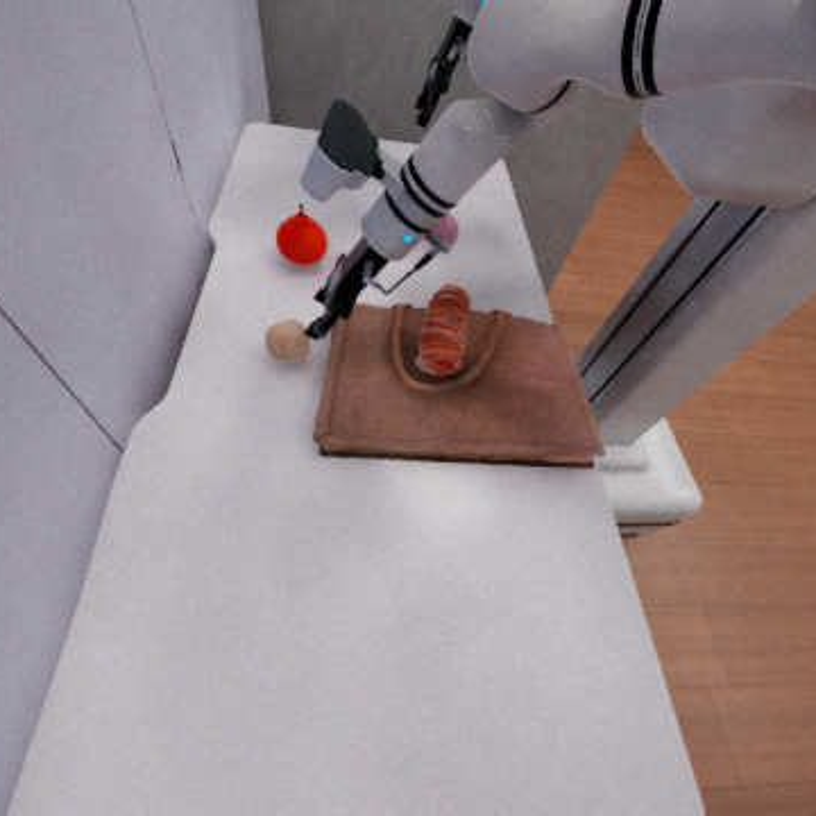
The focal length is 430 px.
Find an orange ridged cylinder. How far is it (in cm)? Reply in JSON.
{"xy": [447, 313], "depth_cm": 60.5}
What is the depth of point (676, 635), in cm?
119.3
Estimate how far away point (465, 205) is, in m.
0.90
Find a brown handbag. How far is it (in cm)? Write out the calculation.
Position in the image: (520, 404)
Edge pixels: (324, 378), (584, 391)
Apparent size = √((584 − 324)² + (391 − 378)²) = 260 px
Real size ≈ 36.2 cm
Distance from the camera = focal length × real size ÷ apparent size = 430 × 36.2 ÷ 260 = 59.9 cm
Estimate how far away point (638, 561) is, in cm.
129.9
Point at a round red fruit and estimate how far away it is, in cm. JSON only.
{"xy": [311, 239], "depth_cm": 67.0}
